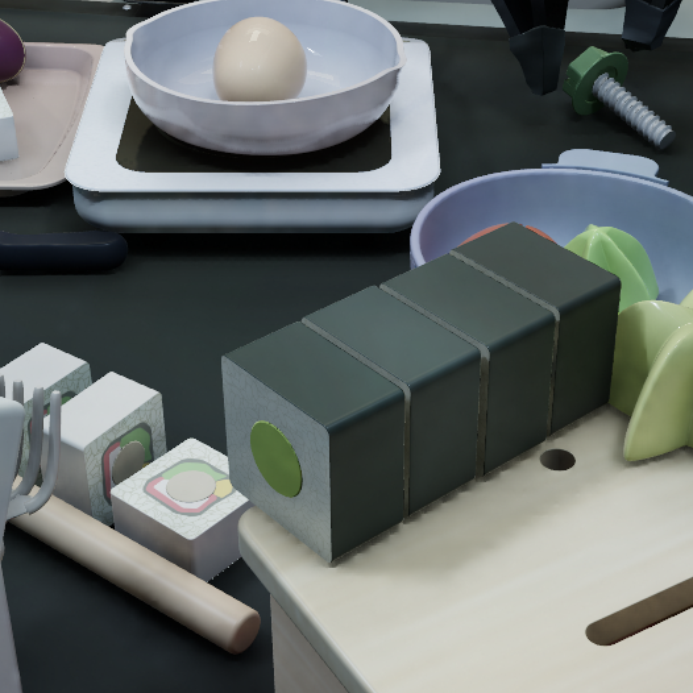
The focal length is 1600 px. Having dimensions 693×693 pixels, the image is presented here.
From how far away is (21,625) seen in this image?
0.490 metres

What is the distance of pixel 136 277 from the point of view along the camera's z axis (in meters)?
0.656

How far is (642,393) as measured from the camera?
0.371 meters

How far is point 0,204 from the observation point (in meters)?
0.707

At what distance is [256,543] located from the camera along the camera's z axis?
14.01 inches

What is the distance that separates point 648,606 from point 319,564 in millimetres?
72

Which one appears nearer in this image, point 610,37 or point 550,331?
point 550,331

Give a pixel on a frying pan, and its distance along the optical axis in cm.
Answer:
(171, 99), 64.2 cm

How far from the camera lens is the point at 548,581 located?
34.4 cm

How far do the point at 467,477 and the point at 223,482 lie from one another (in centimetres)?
15.9

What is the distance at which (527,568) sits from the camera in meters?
0.348

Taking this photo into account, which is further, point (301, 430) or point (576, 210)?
point (576, 210)

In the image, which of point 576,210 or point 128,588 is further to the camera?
point 576,210

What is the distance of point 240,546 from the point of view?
36.3cm

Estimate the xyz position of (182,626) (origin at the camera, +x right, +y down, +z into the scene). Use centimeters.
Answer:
(-5.0, 8.6, 48.8)

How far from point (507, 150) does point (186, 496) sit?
0.306m

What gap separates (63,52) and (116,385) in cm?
33.3

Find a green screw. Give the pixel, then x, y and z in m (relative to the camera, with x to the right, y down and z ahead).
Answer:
(597, 67), at (0.118, -0.131, 0.753)

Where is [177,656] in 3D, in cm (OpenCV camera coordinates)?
(-5.1, 9.3, 47.8)
